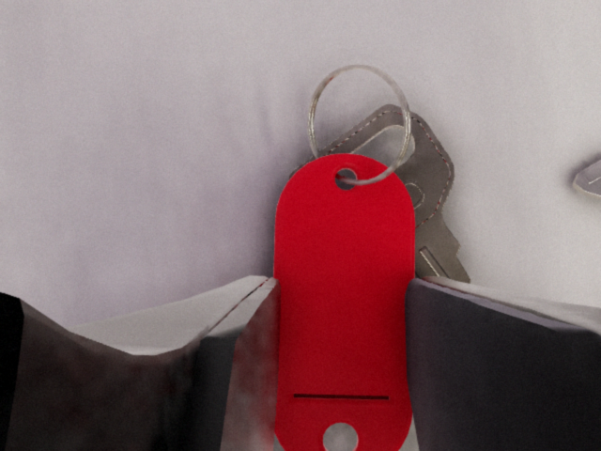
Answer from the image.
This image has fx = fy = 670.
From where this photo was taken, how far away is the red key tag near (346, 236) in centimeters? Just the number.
10.2
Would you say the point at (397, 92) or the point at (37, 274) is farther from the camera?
point at (37, 274)
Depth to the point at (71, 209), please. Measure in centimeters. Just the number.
12.0
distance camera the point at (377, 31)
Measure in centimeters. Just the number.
12.4
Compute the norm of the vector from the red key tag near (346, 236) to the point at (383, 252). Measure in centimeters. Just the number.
0.6
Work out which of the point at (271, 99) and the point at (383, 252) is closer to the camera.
point at (383, 252)
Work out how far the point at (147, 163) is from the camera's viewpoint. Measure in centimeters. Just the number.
12.1
